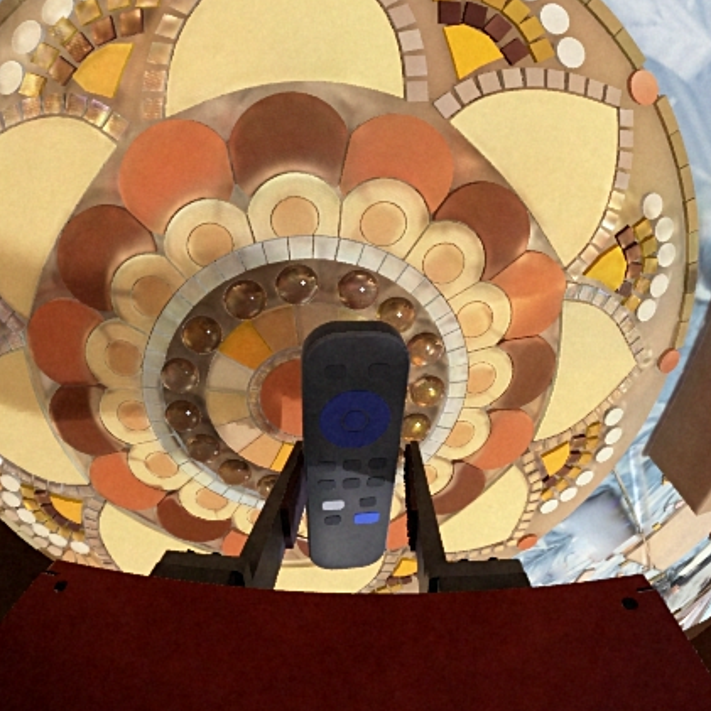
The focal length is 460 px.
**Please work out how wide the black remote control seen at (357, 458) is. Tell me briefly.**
Maybe 0.041 meters.

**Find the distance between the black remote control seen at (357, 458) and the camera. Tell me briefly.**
Its depth is about 0.191 meters.

